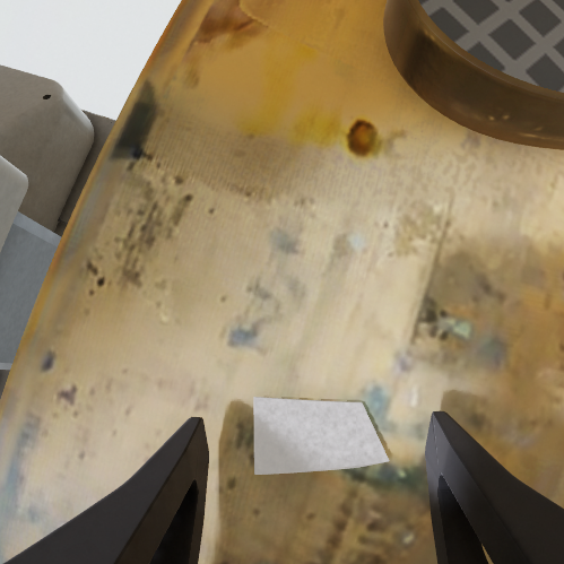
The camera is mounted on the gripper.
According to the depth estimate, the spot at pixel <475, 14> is 5.1 in from the camera.
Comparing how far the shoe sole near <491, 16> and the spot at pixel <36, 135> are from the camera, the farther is the spot at pixel <36, 135>.
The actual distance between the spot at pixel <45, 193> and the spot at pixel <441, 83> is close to 23.7 in.
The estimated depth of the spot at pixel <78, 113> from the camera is 25.5 in.
